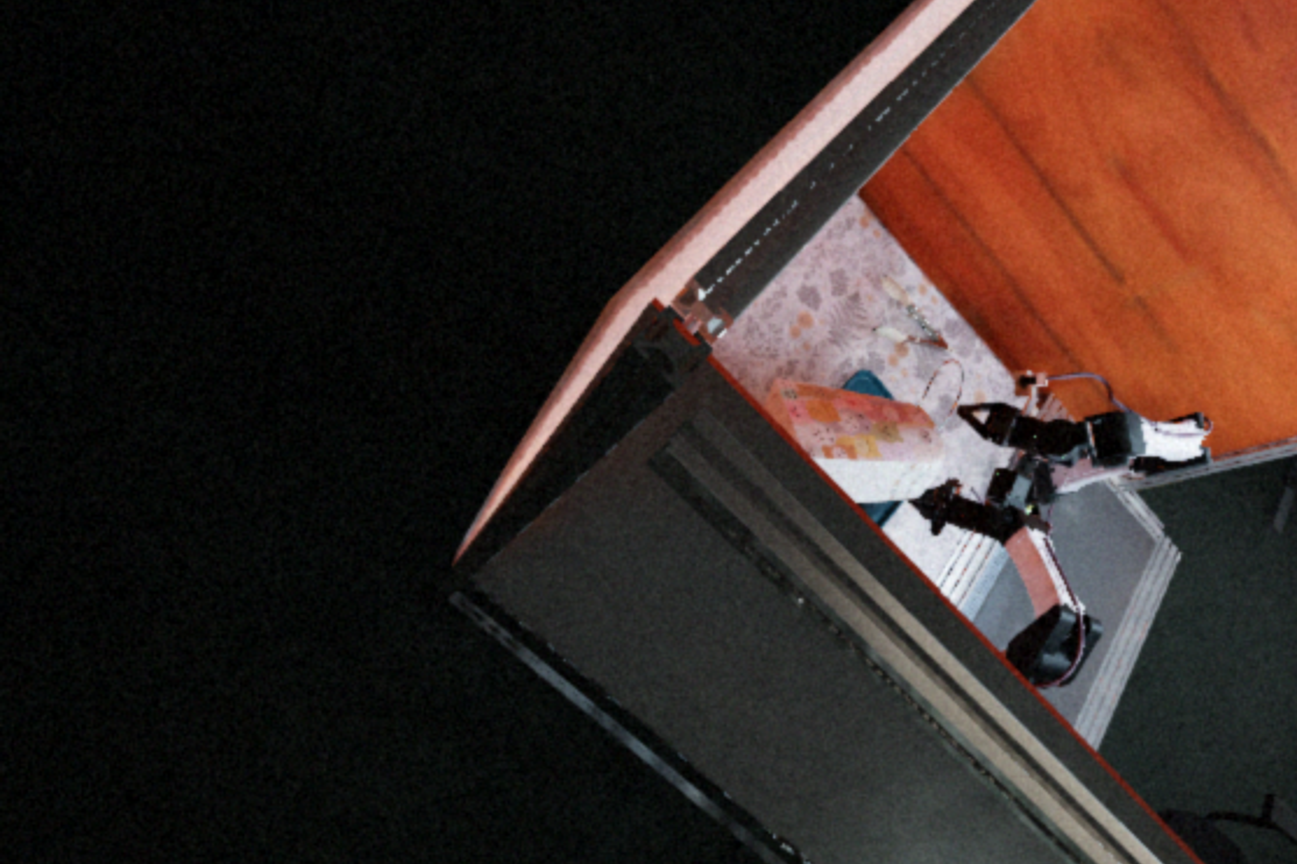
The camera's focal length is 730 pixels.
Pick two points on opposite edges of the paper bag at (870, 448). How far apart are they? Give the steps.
True span ≈ 20.8 cm
Edge pixels: (864, 394), (877, 502)
Apparent span = √((877 − 864)² + (502 − 394)²) = 109 px
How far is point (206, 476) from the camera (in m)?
1.664
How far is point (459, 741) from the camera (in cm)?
180.7
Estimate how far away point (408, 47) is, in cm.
203.2
